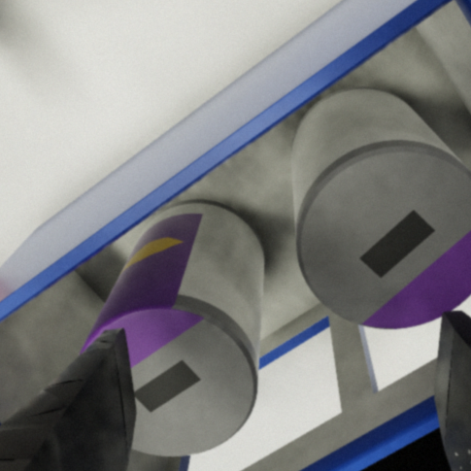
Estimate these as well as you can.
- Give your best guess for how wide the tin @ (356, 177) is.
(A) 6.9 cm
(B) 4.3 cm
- (B) 4.3 cm
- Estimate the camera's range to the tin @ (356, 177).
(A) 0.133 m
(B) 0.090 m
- (A) 0.133 m
